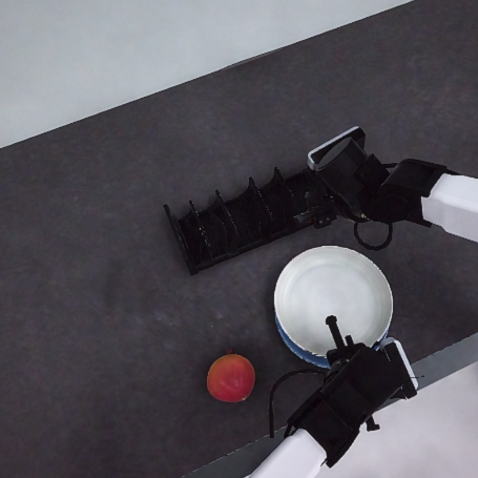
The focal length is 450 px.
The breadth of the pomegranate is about 8 cm.
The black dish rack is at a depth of 89 cm.
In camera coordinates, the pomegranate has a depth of 72 cm.
